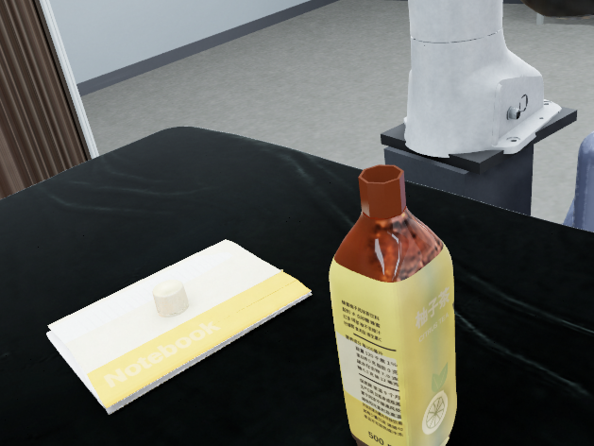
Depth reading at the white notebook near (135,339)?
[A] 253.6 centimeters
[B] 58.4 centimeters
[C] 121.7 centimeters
[B]
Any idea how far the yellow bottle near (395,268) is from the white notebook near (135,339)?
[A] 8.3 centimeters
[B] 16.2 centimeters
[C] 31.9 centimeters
[C]
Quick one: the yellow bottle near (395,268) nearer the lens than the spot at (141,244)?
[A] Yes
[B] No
[A]
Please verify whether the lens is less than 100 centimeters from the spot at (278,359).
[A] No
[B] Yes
[B]
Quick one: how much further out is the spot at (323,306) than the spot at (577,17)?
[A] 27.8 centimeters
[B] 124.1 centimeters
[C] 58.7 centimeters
[A]
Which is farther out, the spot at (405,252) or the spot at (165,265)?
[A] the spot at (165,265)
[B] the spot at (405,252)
[A]
